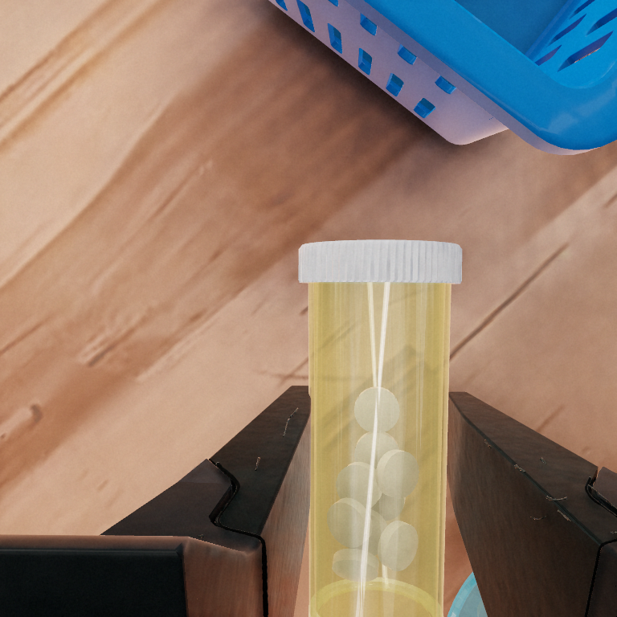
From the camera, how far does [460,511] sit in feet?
0.314

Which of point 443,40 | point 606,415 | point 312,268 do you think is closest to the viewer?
point 443,40

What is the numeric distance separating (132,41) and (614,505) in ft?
0.419

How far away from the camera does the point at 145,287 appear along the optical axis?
0.135 meters

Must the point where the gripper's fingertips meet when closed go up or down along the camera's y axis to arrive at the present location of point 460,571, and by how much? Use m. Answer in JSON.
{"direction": "down", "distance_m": 0.037}

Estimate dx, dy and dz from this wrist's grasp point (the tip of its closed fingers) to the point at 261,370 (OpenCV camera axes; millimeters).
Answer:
(-22, -6, 24)

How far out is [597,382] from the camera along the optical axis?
0.132 metres

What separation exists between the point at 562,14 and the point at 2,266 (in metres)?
0.132

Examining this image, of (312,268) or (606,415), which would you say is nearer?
(312,268)

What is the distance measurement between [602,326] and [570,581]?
0.266ft

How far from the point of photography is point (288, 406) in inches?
3.72

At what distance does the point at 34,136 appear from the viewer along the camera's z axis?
5.33 inches

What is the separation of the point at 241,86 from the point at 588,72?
7.7 centimetres

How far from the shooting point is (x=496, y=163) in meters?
0.133

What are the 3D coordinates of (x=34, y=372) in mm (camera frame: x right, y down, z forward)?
(-60, 14, 135)

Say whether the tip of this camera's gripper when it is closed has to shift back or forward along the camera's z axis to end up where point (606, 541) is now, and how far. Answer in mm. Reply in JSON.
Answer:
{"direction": "back", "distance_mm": 53}

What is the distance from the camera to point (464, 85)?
0.240 ft

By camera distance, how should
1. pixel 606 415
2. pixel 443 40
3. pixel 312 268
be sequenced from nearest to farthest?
1. pixel 443 40
2. pixel 312 268
3. pixel 606 415

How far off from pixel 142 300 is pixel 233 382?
27 mm

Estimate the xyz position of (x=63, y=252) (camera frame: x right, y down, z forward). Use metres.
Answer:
(-0.054, -0.012, 0.135)

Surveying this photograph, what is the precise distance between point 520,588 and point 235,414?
0.239 ft

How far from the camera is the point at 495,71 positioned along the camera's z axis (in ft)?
0.232

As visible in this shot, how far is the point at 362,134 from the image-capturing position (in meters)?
0.134

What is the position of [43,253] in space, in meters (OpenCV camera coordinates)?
(-0.058, -0.012, 0.135)

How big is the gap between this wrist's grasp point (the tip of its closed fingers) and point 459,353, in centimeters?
3.3

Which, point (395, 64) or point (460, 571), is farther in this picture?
point (460, 571)
